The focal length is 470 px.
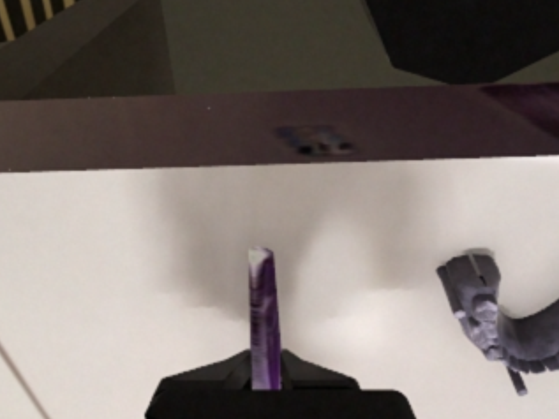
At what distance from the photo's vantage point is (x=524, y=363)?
19.6cm

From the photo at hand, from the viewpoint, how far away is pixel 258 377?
196 mm

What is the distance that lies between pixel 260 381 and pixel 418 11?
0.370 meters

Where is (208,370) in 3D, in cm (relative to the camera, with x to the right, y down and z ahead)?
(-2.2, 5.1, 14.3)

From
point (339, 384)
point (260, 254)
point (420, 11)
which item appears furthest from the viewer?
point (420, 11)

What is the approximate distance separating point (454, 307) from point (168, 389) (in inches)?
4.35

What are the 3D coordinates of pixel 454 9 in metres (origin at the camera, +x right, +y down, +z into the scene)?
(0.155, -0.176, 0.433)

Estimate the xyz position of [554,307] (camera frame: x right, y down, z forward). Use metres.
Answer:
(0.122, 0.044, 0.202)

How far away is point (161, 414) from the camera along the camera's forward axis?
0.115 metres

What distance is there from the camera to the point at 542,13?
43.3 cm

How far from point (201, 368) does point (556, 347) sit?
0.152 metres

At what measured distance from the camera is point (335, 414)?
115 mm

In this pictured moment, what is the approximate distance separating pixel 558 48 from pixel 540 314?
343 mm

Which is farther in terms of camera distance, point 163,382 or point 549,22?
point 549,22

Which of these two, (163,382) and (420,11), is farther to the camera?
(420,11)

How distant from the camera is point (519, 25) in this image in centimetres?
43.9

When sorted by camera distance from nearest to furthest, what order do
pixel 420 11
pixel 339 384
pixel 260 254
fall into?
pixel 339 384
pixel 260 254
pixel 420 11

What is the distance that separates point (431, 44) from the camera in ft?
1.476

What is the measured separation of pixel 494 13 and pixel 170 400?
445 millimetres

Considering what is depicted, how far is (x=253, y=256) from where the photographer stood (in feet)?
0.532

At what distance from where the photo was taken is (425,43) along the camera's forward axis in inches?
17.69

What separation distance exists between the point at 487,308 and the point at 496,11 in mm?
353
